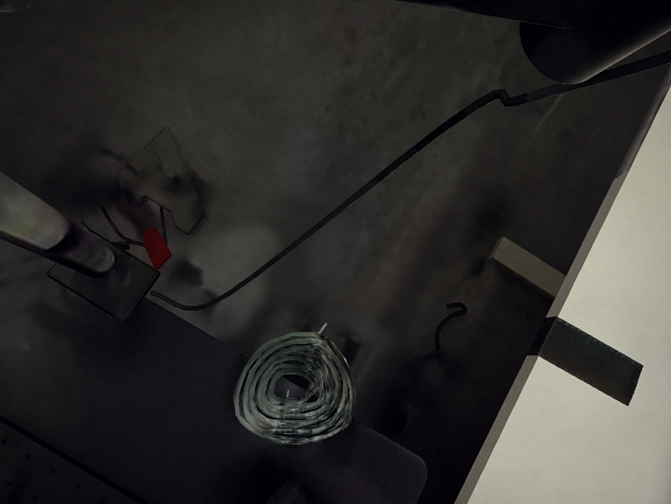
Operator: Which has the larger distance to the camera, pixel (x=169, y=192) or pixel (x=288, y=415)?
[A] pixel (x=169, y=192)
[B] pixel (x=288, y=415)
Robot: A
Operator: Who is nearer to the camera, pixel (x=348, y=337) or pixel (x=188, y=423)?
[A] pixel (x=348, y=337)
[B] pixel (x=188, y=423)
Robot: B
Operator: Estimate the distance that separates pixel (x=524, y=251) and pixel (x=598, y=440).
[A] 40 centimeters
[B] 81 centimeters
[C] 165 centimeters
Robot: B
Operator: Which is more close to camera, pixel (x=524, y=251) or pixel (x=598, y=440)?
[A] pixel (x=524, y=251)
[B] pixel (x=598, y=440)
Robot: B
Operator: Can you tell how far pixel (x=56, y=205) is from the camera?
[A] 60 centimeters
[B] 125 centimeters
Robot: B
Operator: I'd like to know the distance between pixel (x=169, y=192) and pixel (x=288, y=415).
[A] 93 centimeters
[B] 53 centimeters
Robot: A
